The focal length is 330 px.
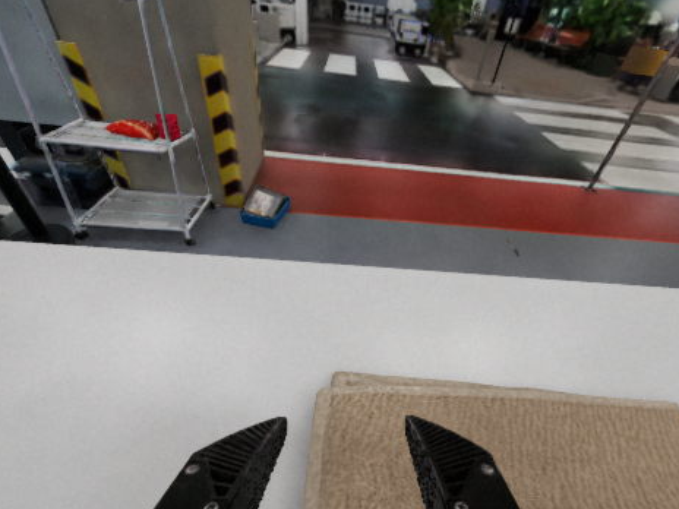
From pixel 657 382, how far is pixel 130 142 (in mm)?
1969

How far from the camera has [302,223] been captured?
81.35 inches

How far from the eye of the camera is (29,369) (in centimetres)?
34.2

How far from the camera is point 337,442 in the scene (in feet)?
0.85

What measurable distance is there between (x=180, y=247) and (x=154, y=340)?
5.120 ft

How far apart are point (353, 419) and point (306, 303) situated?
18.2 cm

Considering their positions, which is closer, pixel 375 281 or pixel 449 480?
pixel 449 480

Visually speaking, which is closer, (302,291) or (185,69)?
(302,291)

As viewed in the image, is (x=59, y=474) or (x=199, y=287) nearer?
(x=59, y=474)

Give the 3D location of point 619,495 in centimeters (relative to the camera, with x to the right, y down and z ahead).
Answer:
(23.3, 20.0, 24.2)

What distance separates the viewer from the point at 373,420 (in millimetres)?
276

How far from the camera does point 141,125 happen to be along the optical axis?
66.54 inches

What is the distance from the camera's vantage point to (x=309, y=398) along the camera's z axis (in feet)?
1.07

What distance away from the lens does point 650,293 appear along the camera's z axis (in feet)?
1.60

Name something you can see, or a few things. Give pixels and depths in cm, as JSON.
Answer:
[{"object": "blue bin", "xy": [255, 209], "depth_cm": 199.1}, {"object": "rack", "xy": [158, 218], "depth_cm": 186.1}]

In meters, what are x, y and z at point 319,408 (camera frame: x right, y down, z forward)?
(-0.016, 0.139, 0.286)

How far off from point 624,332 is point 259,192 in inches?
73.83

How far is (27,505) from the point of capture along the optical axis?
0.832 feet
